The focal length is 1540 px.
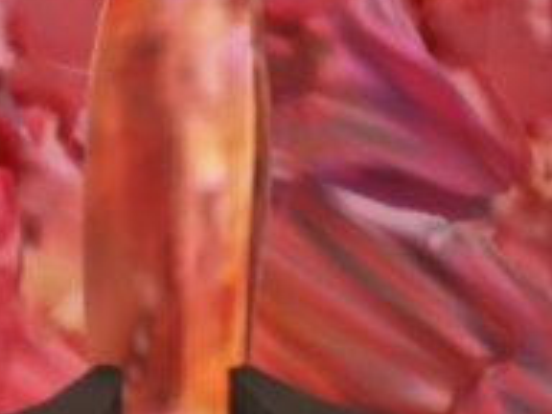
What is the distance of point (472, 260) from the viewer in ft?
0.981

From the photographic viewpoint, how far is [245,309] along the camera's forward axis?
0.186 meters

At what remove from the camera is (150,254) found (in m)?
0.180

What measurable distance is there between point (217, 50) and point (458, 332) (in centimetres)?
12.5

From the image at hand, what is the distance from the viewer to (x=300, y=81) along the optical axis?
0.305m

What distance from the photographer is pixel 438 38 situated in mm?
316

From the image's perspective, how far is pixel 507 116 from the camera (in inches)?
12.30

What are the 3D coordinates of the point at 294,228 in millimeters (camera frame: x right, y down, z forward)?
(4, 5, 325)

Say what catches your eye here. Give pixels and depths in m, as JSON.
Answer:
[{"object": "mottled orange chili", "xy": [148, 107], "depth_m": 0.179}]

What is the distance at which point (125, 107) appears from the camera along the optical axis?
179 mm

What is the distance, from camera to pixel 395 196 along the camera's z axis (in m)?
0.302

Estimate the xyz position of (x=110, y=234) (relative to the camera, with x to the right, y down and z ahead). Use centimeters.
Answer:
(-2.0, 0.3, 18.2)
